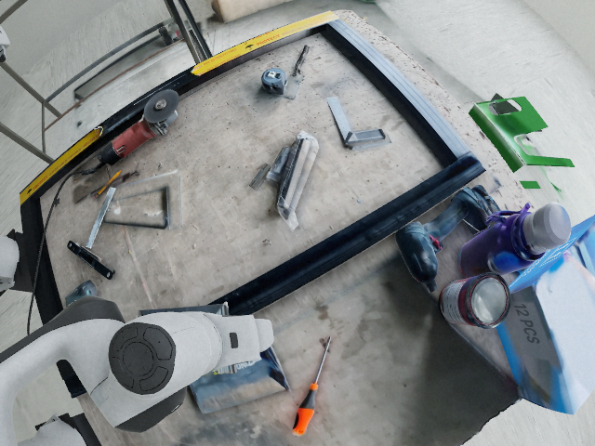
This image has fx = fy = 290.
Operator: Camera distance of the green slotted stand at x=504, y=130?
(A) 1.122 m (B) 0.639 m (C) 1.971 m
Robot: A
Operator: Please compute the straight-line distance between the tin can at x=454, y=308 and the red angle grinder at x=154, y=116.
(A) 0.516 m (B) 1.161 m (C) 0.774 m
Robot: C
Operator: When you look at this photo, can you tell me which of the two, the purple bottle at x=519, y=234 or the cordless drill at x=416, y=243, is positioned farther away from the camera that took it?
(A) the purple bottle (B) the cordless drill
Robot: B
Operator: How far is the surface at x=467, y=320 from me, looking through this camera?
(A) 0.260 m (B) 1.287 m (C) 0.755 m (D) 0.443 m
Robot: D
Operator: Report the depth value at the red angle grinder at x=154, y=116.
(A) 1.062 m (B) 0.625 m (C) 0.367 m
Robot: B
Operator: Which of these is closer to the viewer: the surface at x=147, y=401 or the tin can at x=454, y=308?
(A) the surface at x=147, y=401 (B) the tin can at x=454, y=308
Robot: A
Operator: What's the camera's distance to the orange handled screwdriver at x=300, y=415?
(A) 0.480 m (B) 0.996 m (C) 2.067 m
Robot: A
